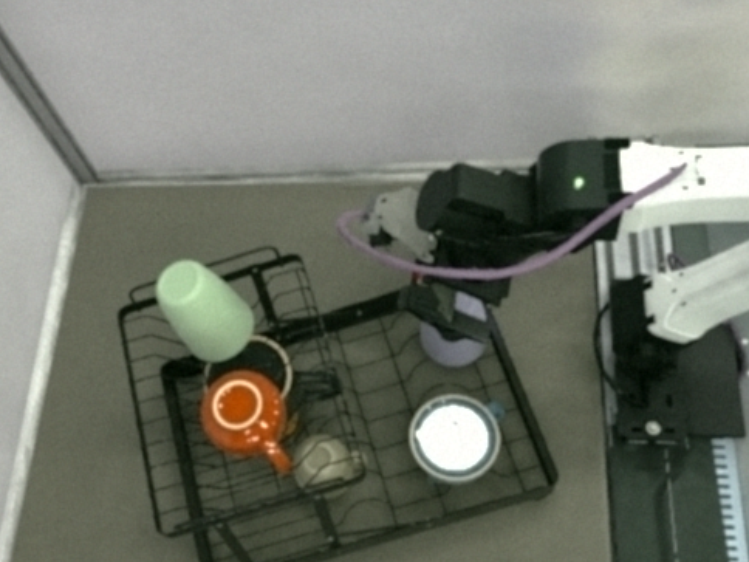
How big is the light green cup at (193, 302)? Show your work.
True span ≈ 12.1 cm
Opposite edges: (162, 271), (240, 349)
Apparent span = √((240 − 162)² + (349 − 271)²) = 110 px
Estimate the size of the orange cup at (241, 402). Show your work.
True span ≈ 8.5 cm
Opposite edges: (238, 371), (248, 457)
Apparent span = √((248 − 238)² + (457 − 371)²) = 87 px
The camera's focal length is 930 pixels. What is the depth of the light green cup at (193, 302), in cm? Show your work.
Depth = focal length × true span / apparent span = 930 × 12.1 / 110 = 102.3 cm
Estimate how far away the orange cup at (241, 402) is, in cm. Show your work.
Depth = focal length × true span / apparent span = 930 × 8.5 / 87 = 90.9 cm
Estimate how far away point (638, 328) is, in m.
0.95
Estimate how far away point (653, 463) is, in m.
1.04
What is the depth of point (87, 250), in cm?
133.0
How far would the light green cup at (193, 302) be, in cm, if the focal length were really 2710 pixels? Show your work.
Depth = focal length × true span / apparent span = 2710 × 12.1 / 110 = 298.1 cm
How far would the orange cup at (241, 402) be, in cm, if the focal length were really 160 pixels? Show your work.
Depth = focal length × true span / apparent span = 160 × 8.5 / 87 = 15.6 cm
